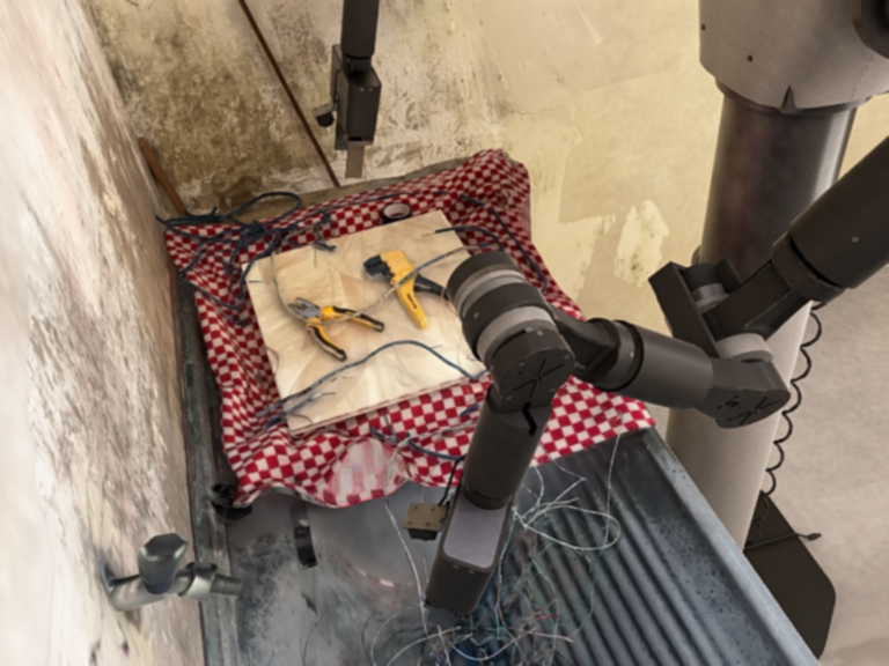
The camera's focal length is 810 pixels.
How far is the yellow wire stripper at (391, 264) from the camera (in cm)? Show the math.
True size ≈ 6.5 cm
Edge pixels: (369, 279), (406, 256)
Size in pixels = √((406 - 369)² + (279 - 256)²) = 44 px
Depth = focal length · true size / size in pixels = 810 · 6.5 / 44 = 119.7 cm
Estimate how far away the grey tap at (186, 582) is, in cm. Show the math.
True size ≈ 8.0 cm
Edge pixels: (110, 593), (230, 576)
Size in pixels = √((230 - 110)² + (593 - 576)²) = 121 px
Depth = focal length · true size / size in pixels = 810 · 8.0 / 121 = 53.6 cm
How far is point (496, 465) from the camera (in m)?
0.584
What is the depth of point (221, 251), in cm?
131.8
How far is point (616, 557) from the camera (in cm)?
88.2
